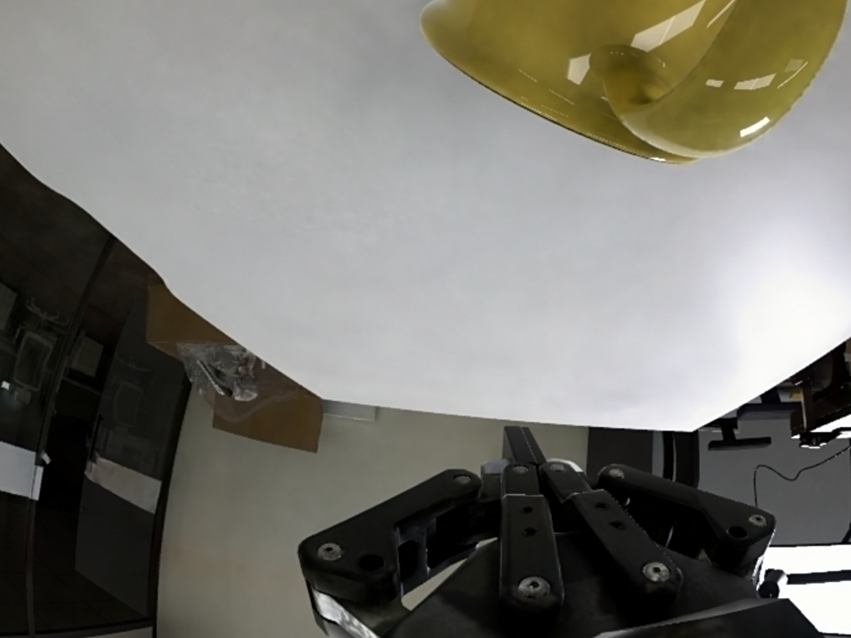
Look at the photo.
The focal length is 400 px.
**I'm trying to aim at the spot at (x=263, y=200) — tell me the sideways and up/down shift. In cm, please. Roughly is fine. Count right and up as positive.**
[-16, 13]

**I'm trying to aim at the spot at (x=355, y=292) — tell me the sideways and up/down shift. In cm, please. Roughly is fine. Positive means right and up.**
[-12, 6]

**How far does the hand need to go straight ahead to be even with the spot at (x=263, y=200)? In cm, please. Roughly is fine.**
11

**What's the camera's distance to the spot at (x=355, y=292)? In cm, please. Roughly is fine.**
37

